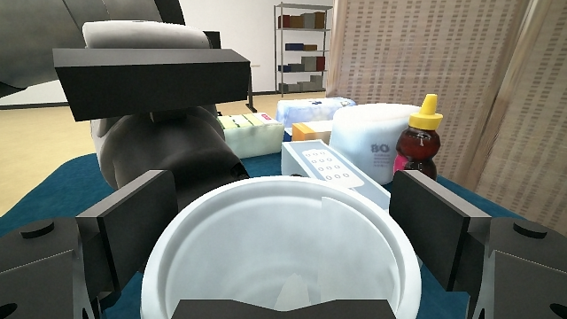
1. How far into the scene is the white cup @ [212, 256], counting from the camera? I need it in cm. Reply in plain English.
The white cup @ [212, 256] appears at a camera distance of 9.4 cm.
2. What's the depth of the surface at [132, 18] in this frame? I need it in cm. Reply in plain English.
The picture puts the surface at [132, 18] at a depth of 16.3 cm.
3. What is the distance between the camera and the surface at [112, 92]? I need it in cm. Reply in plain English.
The z-distance from the camera to the surface at [112, 92] is 11.4 cm.
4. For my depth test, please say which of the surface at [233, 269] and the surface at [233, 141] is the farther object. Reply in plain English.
Of the two, the surface at [233, 269] and the surface at [233, 141], the farther is the surface at [233, 141].
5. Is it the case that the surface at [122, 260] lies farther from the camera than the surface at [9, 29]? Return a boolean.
False
